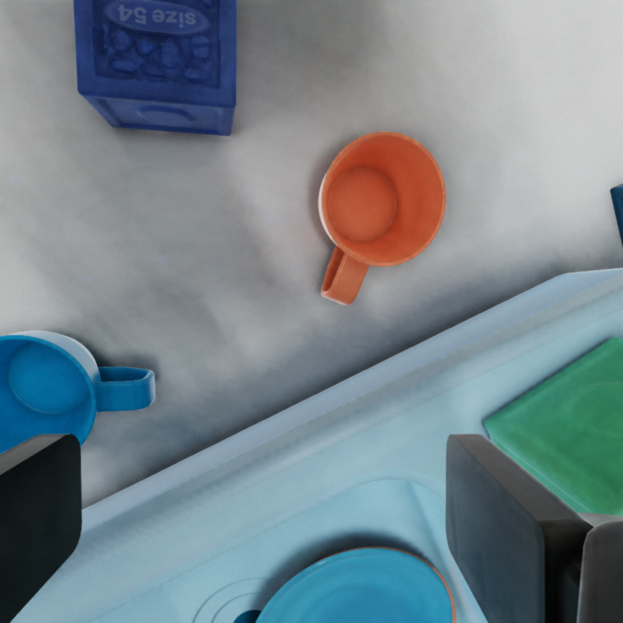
To grasp the orange mug at pixel [370, 190], the jaws have to slide right.
The in-plane displacement between the gripper axis and the spot at [174, 484] amounts to 4.9 cm left and 4.7 cm down.
The gripper is lined up with the spot at [487, 139] once it moves 10.0 cm right and 11.3 cm up.
Along its own axes, the gripper should go toward the spot at [398, 266] by 5.5 cm right and 4.7 cm up.
